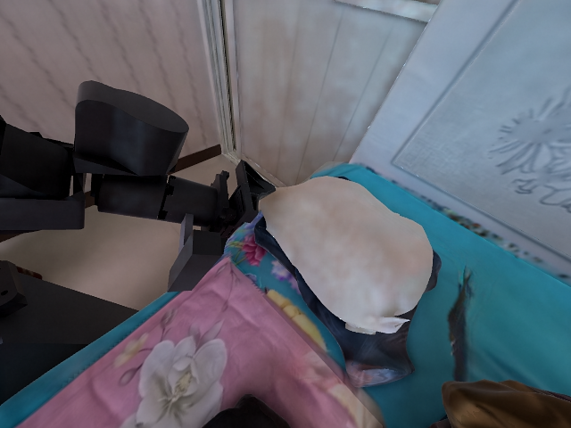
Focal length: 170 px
**Question:** camera to the cream garment at (337, 222) distance pls
Use cm.
**Answer:** 24.3

**Question:** Give the depth of point (39, 424) relative to the camera. Use cm.
**Answer:** 17.4

**Question:** Compute the depth of point (169, 376) in camera coordinates. Use cm.
**Answer:** 19.6

**Question:** Relative to the camera, is point (4, 363) farther off than point (248, 132)?
**Answer:** No.

